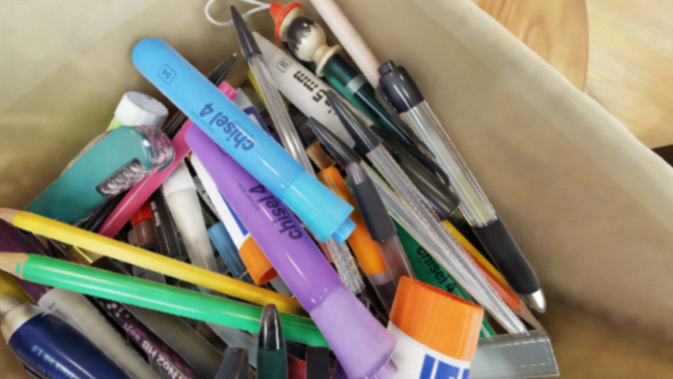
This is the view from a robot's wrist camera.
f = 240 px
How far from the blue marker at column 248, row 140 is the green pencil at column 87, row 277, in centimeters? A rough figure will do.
8 centimeters.
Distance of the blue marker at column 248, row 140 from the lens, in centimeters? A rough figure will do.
9 centimeters.
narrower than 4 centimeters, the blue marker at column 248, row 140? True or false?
True.
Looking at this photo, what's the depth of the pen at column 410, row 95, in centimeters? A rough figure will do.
9 centimeters.
